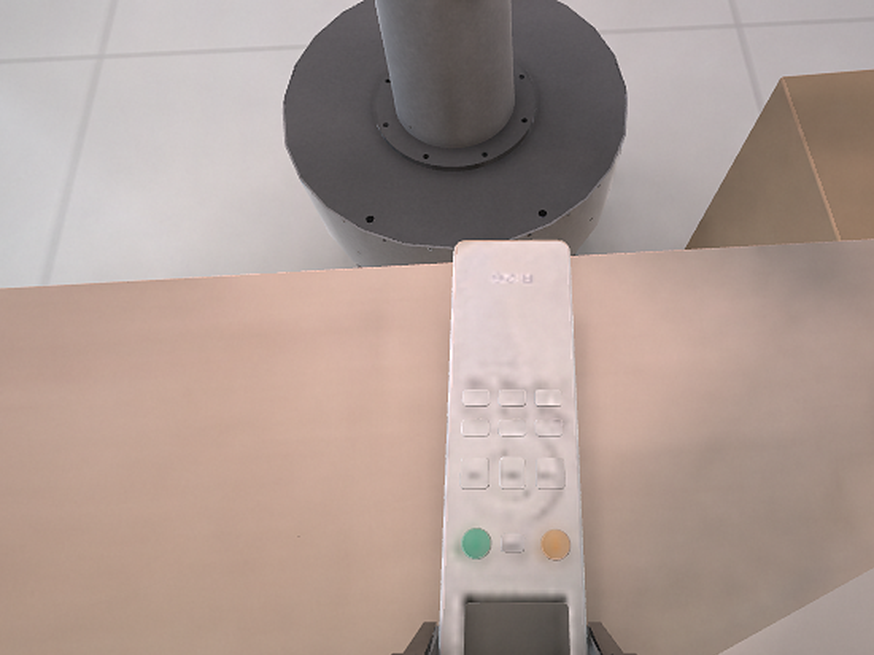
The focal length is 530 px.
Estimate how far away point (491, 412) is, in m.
0.19
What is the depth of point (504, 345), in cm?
19.9
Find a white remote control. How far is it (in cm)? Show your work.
Pixel: (518, 450)
Opposite edges: (444, 464), (580, 464)
Span in pixels = 580 - 444 = 136 px
Physical span ~ 4.7 cm
Distance from the camera = focal length * physical span / span in pixels = 530 * 4.7 / 136 = 18.3 cm
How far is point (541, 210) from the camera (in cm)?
76.8
